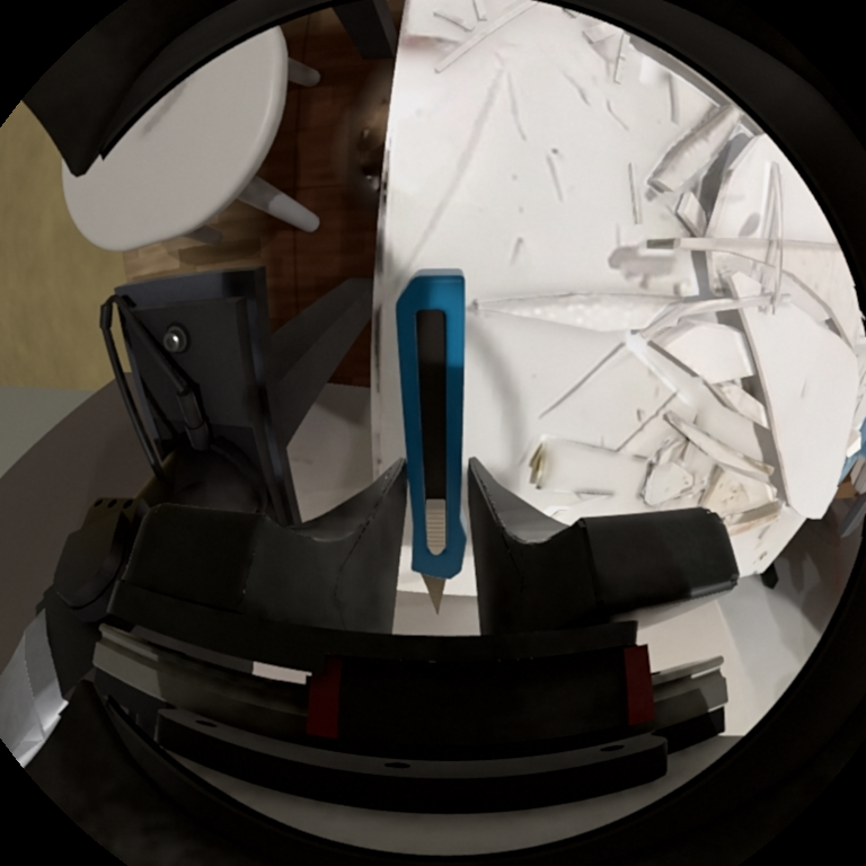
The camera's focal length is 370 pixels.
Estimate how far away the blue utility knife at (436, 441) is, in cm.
12.8
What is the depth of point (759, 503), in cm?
20.7
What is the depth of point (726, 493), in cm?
20.0
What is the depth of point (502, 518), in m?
0.082
